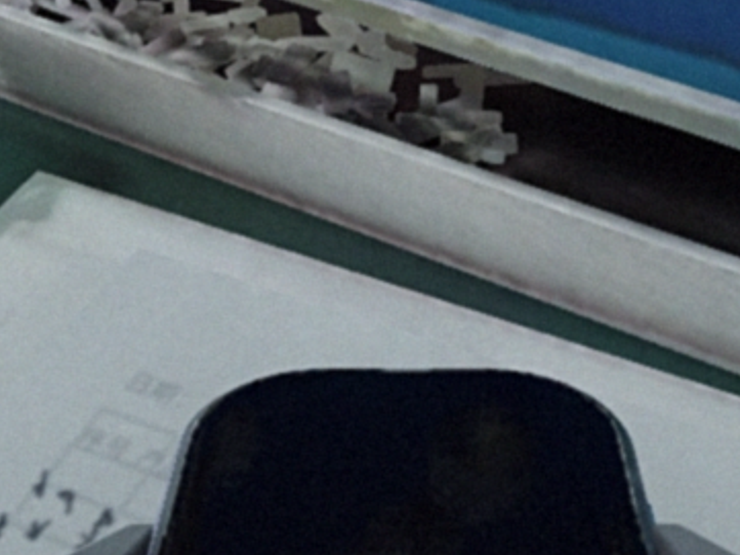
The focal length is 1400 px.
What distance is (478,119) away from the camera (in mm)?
217

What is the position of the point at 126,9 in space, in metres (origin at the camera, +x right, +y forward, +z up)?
(-0.042, 0.244, 0.046)

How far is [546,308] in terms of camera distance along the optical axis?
0.660 feet

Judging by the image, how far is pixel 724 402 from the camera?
0.185 metres

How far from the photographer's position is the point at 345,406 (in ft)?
0.386

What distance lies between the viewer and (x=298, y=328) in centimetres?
19.6

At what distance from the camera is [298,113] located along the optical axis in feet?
0.674

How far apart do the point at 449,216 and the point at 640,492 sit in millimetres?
96

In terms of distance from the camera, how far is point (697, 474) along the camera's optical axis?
0.175m

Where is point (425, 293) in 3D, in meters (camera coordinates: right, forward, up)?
(0.008, 0.204, -0.002)

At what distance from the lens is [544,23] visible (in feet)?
0.593

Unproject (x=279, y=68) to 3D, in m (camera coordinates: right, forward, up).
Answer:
(-0.014, 0.218, 0.032)

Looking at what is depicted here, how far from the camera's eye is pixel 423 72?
0.224 meters
